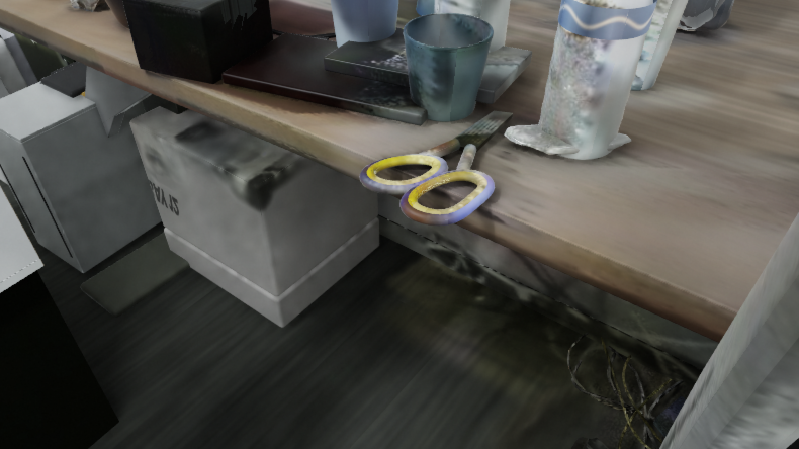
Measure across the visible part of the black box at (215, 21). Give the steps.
True size ≈ 14.3 cm
Endpoints: (133, 42), (269, 8)
Size in the image = sqrt((269 - 133)^2 + (42 - 8)^2) = 140 px
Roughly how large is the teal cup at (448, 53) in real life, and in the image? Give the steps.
True size ≈ 9.7 cm
Endpoints: (448, 13), (448, 122)
Size in the image = 122 - 13 = 109 px
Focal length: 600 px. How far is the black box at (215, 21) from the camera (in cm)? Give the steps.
Depth = focal length * true size / size in the image = 600 * 14.3 / 140 = 61.3 cm
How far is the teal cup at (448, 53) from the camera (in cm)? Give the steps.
Depth = focal length * true size / size in the image = 600 * 9.7 / 109 = 53.4 cm
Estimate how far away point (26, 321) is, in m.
0.941
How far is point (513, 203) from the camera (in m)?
0.445
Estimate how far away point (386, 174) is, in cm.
49.5
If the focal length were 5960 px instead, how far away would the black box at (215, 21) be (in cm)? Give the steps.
Depth = focal length * true size / size in the image = 5960 * 14.3 / 140 = 608.8 cm
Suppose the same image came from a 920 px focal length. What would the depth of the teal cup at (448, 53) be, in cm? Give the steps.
Depth = focal length * true size / size in the image = 920 * 9.7 / 109 = 81.9 cm
